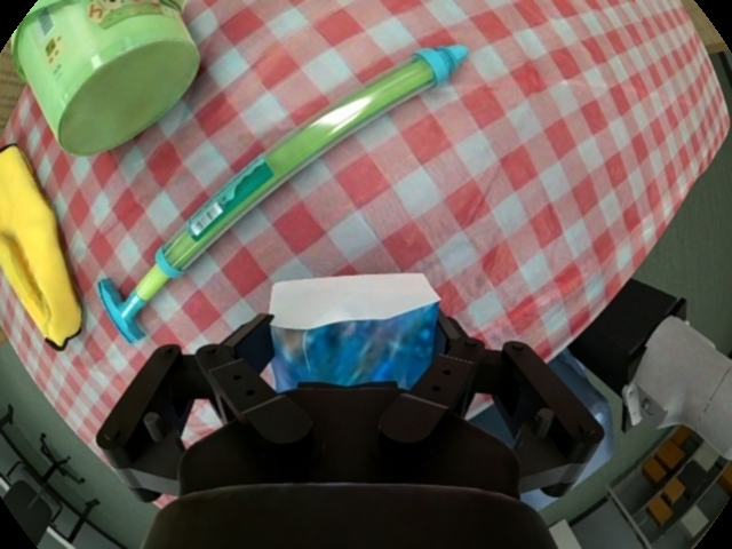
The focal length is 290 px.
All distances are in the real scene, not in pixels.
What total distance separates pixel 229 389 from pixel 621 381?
0.549 m

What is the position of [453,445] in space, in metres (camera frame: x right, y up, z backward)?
(0.021, -0.041, -0.060)

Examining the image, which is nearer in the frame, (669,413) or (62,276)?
(62,276)

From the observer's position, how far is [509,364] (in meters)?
0.095

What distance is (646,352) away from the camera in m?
0.278

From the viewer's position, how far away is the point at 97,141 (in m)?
0.140

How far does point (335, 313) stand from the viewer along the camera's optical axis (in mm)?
127

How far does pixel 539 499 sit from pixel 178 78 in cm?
69.6

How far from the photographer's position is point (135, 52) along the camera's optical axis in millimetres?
95

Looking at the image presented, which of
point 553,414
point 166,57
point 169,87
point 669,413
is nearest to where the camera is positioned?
point 553,414

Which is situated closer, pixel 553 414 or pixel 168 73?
pixel 553 414

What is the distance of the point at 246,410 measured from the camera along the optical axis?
0.206ft

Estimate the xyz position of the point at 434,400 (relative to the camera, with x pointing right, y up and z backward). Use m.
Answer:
(0.017, -0.032, -0.068)

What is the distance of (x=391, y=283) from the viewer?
0.162 meters

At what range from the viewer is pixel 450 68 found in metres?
0.176

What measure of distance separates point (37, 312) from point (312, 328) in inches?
13.96

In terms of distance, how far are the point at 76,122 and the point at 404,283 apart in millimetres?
233

